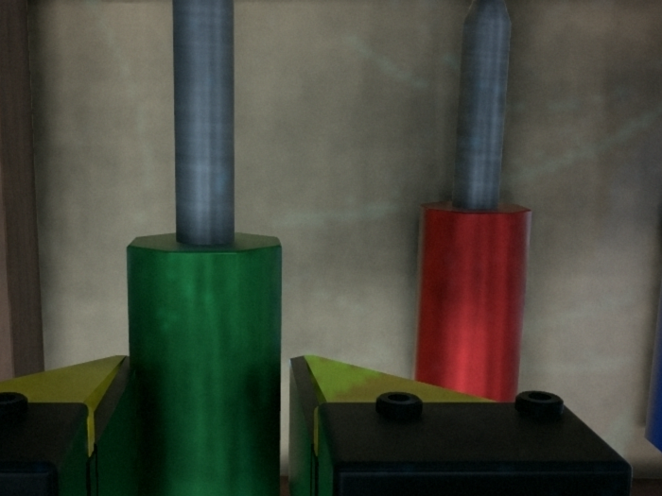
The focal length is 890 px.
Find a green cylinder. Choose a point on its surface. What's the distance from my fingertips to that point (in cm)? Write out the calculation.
Where the fingertips would meet: at (209, 427), depth ≈ 11.8 cm
Green cylinder: at (234, 384), depth ≈ 10.1 cm
Forward = object depth - fingertip depth = 10.1 - 11.8 = -1.7 cm
Right of the fingertips ≈ 0.3 cm
Down from the fingertips ≈ -0.7 cm
Total distance = sqrt(forward^2 + right^2 + down^2) = sqrt((-1.7)^2 + 0.3^2 + (-0.7)^2) = 1.9 cm
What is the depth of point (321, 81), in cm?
16.2
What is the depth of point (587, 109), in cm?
16.3
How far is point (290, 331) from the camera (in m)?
0.173
